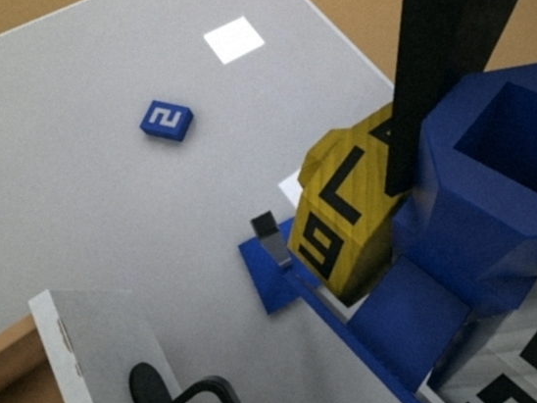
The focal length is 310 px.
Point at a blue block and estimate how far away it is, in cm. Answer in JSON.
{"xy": [165, 117], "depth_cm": 37.7}
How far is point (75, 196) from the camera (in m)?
0.356
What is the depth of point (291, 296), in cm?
31.1
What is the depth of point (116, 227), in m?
0.343
